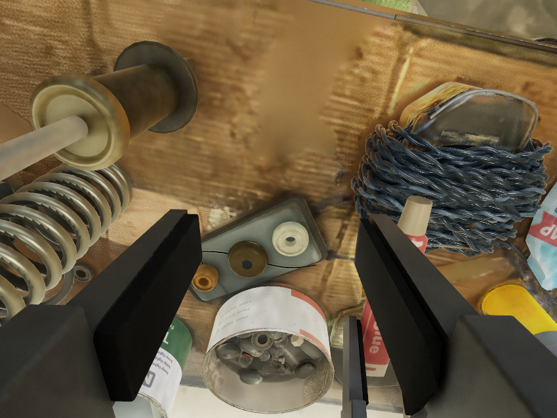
Input: I want to touch the brown flanged cylinder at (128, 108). How should I move, in my own frame? Answer in a sentence.
Output: That's 3.0 in to the left, 0.9 in up and 4.1 in forward.
Input: Lining up with the spot at (174, 117) — what's the left/right and up/down move for the gripper? Answer in a sentence.
Output: Move 3.2 in to the left and 0.5 in up to align with the spot at (174, 117).
Input: The blue twisted cord at (482, 196) closer than 3 in to the fingertips? Answer yes or no.
Output: no
